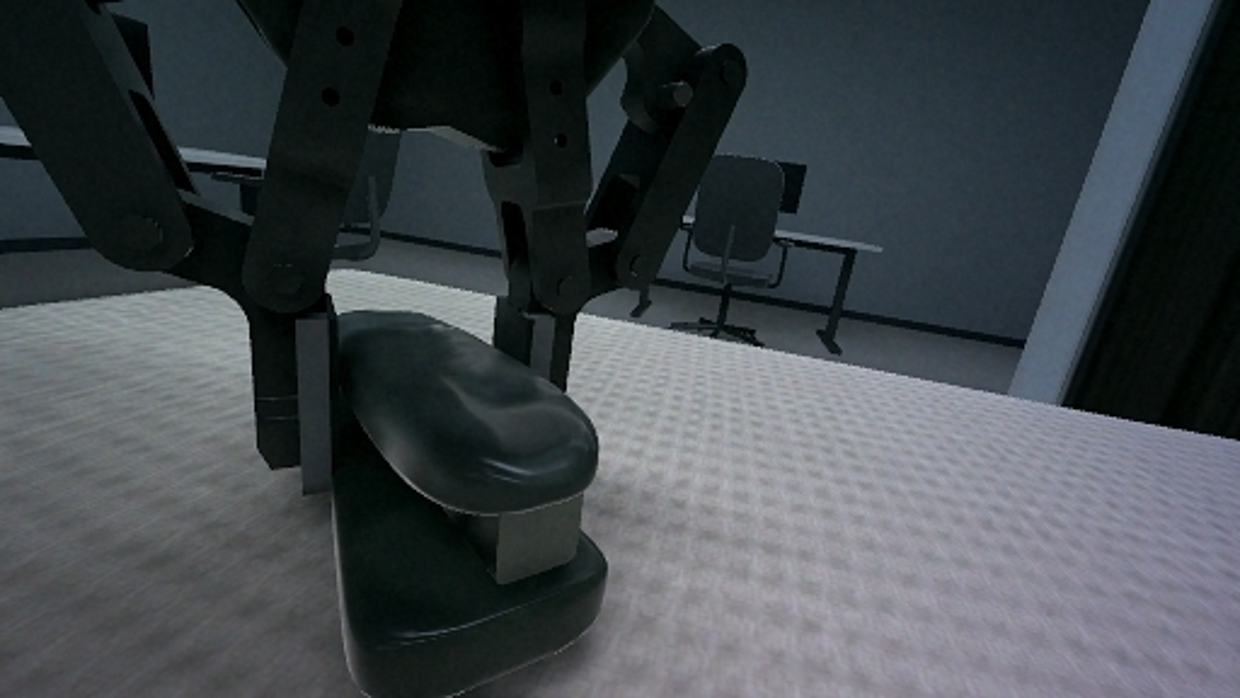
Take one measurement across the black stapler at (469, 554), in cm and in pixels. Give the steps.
True size ≈ 6.6 cm
Edges: (469, 334), (469, 687)
Size in the image = 687 - 334 = 353 px
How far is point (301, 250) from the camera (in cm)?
9.0
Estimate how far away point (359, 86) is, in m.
0.08
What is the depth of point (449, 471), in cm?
7.2
